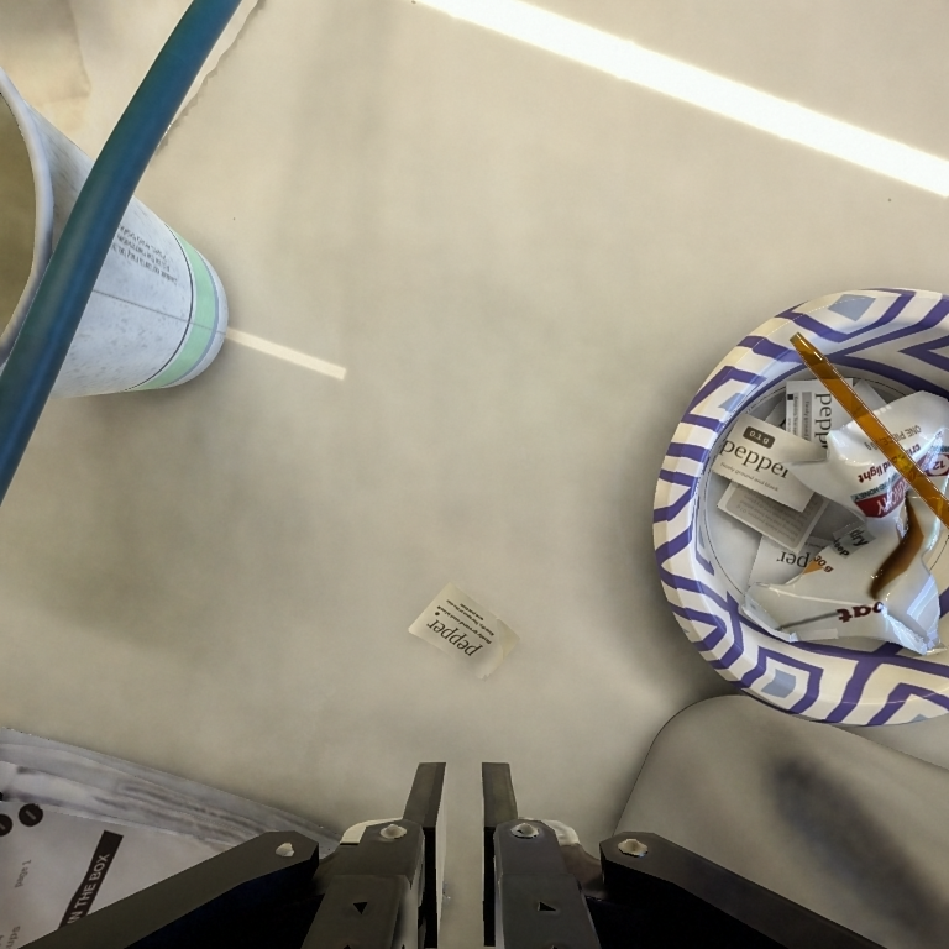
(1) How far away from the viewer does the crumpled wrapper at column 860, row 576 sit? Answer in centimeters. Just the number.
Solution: 21.2
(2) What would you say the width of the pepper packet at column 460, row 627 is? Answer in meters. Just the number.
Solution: 0.025
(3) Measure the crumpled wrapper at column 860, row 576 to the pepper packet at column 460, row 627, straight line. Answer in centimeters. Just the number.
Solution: 15.1
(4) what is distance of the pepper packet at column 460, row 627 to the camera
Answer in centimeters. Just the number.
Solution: 23.9
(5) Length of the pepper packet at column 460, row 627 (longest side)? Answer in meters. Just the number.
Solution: 0.038
